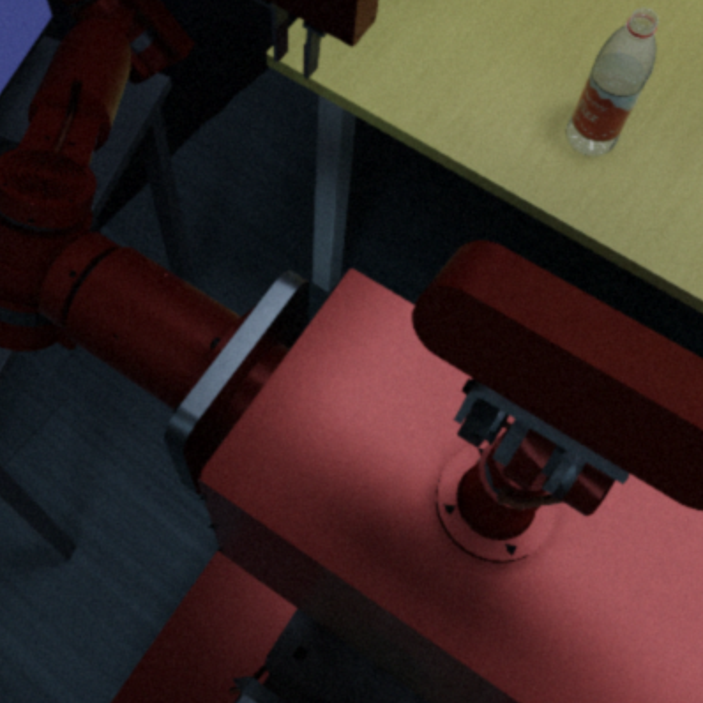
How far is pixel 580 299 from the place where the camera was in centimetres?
43.9

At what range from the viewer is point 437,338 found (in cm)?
44.6

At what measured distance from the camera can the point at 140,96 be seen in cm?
129.5

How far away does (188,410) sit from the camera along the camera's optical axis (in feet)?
2.018

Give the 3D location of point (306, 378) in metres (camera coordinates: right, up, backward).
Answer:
(-0.028, -0.016, -0.610)

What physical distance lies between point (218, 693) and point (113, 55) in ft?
3.167

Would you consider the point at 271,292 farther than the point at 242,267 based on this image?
No

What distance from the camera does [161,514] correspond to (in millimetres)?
1787

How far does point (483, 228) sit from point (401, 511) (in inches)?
59.98

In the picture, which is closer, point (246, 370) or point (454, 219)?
point (246, 370)

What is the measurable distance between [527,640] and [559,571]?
4.2 cm

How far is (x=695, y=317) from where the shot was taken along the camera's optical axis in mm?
1994

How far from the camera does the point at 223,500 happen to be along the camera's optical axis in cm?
59.2

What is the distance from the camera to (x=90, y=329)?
682mm

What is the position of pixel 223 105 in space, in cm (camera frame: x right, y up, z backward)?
(-28.3, 54.3, -211.5)

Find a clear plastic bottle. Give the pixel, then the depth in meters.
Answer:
(617,92), 1.109 meters

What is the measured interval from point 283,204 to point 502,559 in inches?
61.09

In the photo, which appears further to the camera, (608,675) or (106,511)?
(106,511)
